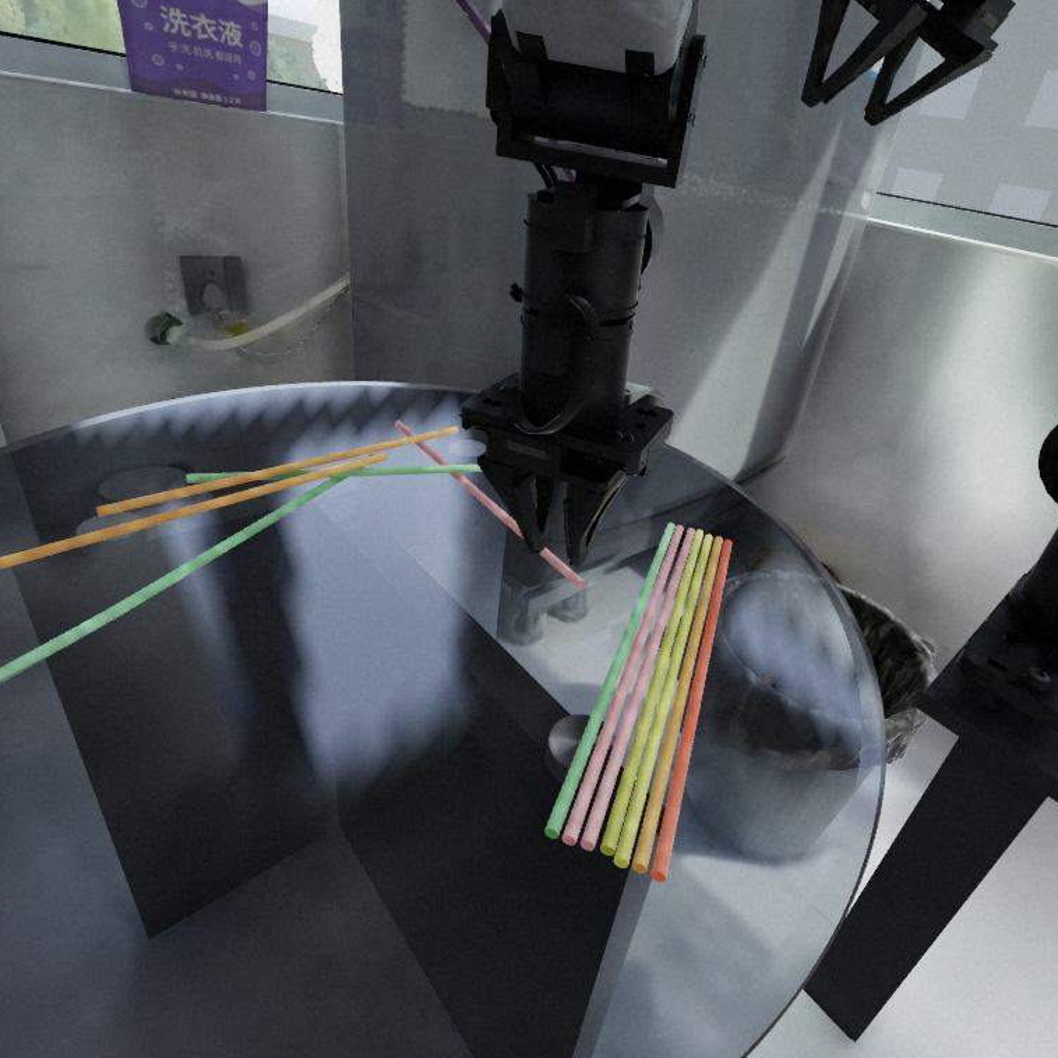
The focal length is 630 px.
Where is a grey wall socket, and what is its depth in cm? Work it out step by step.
Pixel: (225, 279)
Opposite edges: (212, 255), (216, 312)
Size in the image = √((216 − 212)² + (312 − 255)²) = 57 px
True size ≈ 8.7 cm
Depth = focal length × true size ÷ size in the image = 630 × 8.7 ÷ 57 = 96.2 cm
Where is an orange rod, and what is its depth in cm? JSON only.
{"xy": [388, 444], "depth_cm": 50.0}
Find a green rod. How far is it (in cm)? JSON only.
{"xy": [602, 702], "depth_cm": 31.4}
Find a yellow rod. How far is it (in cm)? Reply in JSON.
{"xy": [641, 793], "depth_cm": 27.4}
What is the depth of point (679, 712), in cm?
31.6
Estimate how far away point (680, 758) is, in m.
0.29
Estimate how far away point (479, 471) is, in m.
0.50
